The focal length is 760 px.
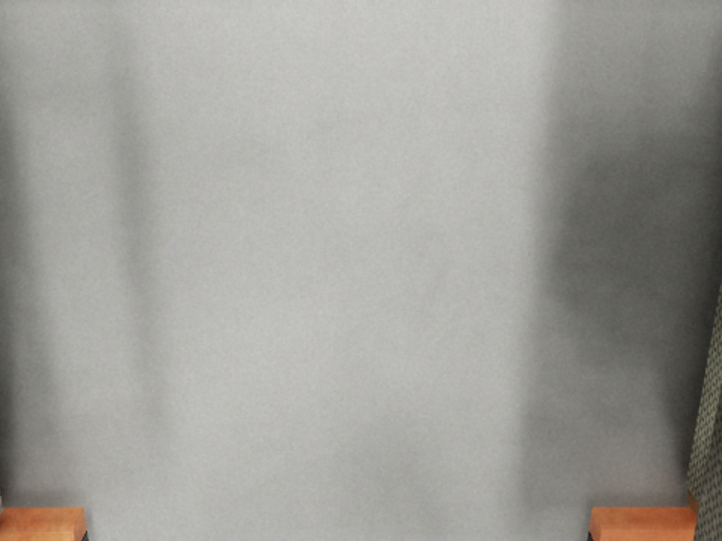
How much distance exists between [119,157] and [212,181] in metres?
0.04

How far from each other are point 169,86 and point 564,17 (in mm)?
164

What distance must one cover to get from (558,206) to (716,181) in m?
0.07

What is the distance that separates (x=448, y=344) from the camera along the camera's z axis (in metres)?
0.36

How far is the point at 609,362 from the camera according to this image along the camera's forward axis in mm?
363

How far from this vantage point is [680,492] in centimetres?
39.1

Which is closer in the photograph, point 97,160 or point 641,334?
point 97,160

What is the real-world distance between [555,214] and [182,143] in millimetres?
165

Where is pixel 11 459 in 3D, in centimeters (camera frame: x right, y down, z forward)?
(-17.3, 9.4, 37.6)

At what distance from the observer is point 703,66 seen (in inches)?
12.35

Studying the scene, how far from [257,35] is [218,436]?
192 millimetres

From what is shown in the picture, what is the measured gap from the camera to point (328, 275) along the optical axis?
344mm

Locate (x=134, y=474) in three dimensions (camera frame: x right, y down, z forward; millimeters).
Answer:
(-114, 102, 380)

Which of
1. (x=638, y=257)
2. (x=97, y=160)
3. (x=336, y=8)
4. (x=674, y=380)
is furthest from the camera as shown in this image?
(x=674, y=380)

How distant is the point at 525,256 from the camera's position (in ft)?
1.12

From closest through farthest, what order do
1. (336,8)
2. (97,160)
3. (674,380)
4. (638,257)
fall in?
(336,8) < (97,160) < (638,257) < (674,380)

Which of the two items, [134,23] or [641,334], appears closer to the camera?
[134,23]

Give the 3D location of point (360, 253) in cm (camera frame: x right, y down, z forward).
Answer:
(0.0, -0.8, 34.0)

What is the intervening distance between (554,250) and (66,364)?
0.765 feet

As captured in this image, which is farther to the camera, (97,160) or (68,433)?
(68,433)

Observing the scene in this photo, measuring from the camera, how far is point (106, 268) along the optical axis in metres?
0.34

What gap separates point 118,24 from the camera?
30.3 cm

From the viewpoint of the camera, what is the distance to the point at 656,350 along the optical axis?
36.1 centimetres
